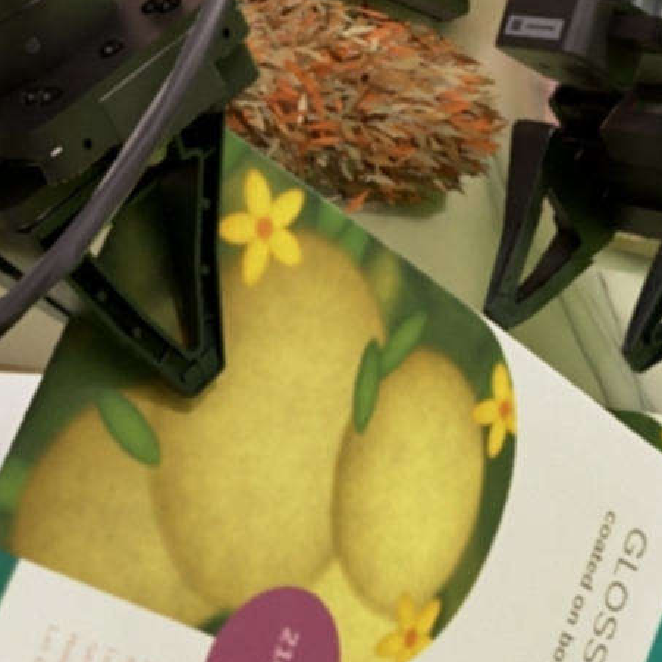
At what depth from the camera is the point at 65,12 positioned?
34.7 centimetres

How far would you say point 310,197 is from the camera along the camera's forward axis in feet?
1.438

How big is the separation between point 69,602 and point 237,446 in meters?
0.063

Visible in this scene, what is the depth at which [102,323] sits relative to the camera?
0.384 metres

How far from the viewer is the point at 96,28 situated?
1.163 feet

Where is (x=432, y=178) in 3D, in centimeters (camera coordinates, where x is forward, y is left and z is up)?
(75.4, -4.9, 7.4)

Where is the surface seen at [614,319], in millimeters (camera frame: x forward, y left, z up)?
(932, -169, 7)

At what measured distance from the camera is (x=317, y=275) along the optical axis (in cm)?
44.4

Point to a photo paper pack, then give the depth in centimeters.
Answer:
(363, 546), 47.3 centimeters

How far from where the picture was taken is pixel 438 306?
48.1 cm

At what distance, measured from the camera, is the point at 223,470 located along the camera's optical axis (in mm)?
430

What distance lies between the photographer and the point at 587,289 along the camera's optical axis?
0.920 meters
